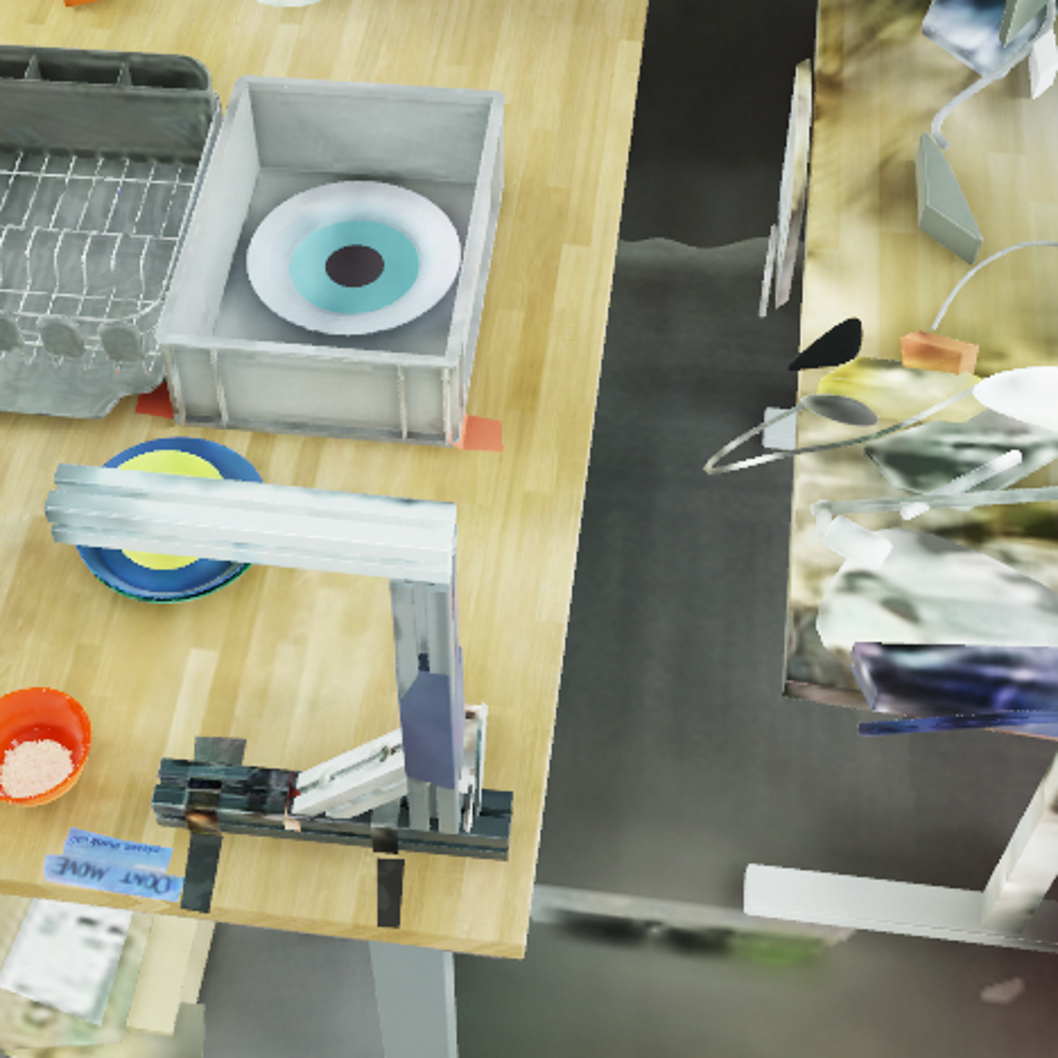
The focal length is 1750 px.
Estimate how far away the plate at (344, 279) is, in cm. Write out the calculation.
True size ≈ 22.9 cm
Edges: (246, 257), (460, 257)
Size in pixels = 460 - 246 = 214 px
Distance = focal length × true size / size in pixels = 1750 × 22.9 / 214 = 187.3 cm
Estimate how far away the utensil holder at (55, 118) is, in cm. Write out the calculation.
True size ≈ 12.1 cm
Edges: (66, 157), (74, 48)
Size in pixels = √((74 - 66)² + (157 - 48)²) = 109 px
Distance = focal length × true size / size in pixels = 1750 × 12.1 / 109 = 194.3 cm
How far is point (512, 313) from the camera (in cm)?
184.7
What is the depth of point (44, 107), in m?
1.882
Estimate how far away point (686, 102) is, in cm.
269.7
